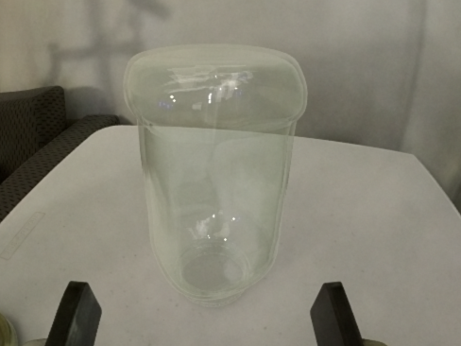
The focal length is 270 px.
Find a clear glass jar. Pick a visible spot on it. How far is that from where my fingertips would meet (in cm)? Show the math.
Where the fingertips would meet: pixel (205, 273), depth: about 10.6 cm
Clear glass jar: pixel (200, 156), depth: about 10.4 cm
Forward = object depth - fingertip depth = 10.4 - 10.6 = -0.2 cm
Right of the fingertips: about -0.2 cm
Down from the fingertips: about -4.6 cm
Straight-line distance = sqrt(forward^2 + right^2 + down^2) = sqrt((-0.2)^2 + (-0.2)^2 + (-4.6)^2) = 4.6 cm
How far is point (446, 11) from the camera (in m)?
0.362
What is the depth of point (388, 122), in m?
0.571
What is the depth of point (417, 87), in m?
0.498
